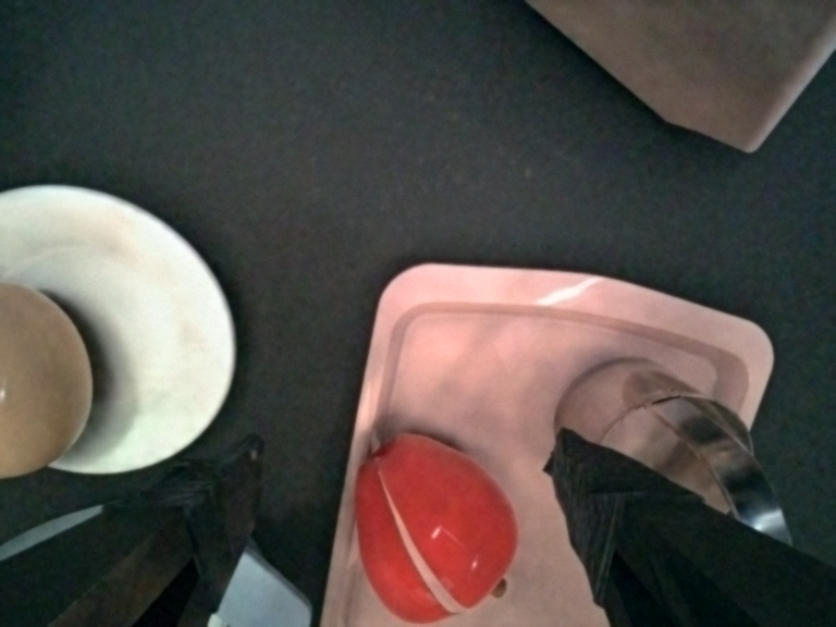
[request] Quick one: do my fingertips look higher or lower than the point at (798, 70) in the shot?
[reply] Lower.
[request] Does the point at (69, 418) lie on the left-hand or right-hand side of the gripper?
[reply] Left.
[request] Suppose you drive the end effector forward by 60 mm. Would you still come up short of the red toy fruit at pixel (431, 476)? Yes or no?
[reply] No.
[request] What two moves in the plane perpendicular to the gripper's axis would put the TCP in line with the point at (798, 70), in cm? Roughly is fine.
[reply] 8 cm right, 7 cm up.
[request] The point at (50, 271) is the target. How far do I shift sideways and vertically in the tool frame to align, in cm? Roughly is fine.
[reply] 12 cm left, 1 cm up.
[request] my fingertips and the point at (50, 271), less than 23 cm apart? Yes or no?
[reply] Yes.
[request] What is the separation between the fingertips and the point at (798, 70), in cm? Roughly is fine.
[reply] 12 cm.
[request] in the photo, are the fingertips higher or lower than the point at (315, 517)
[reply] Higher.
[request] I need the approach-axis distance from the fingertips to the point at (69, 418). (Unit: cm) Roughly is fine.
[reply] 4 cm.
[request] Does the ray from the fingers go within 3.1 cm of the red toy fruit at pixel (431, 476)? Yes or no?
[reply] No.
